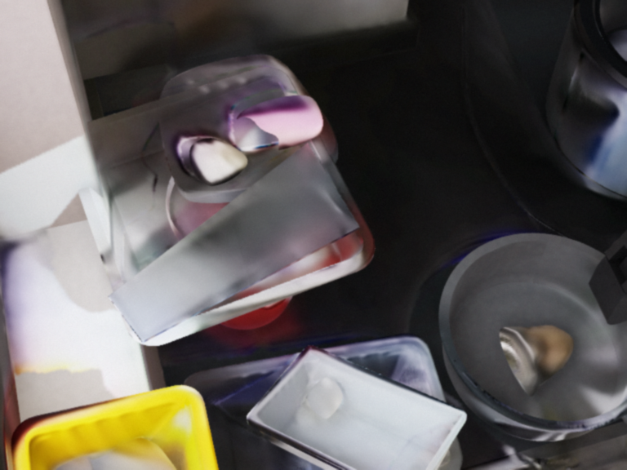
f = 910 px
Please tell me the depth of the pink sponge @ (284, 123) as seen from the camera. Close to 733 millimetres.
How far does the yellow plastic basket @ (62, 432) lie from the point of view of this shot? Estimated at 590 millimetres.
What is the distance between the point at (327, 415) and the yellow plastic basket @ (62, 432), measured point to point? roughly 236 millimetres
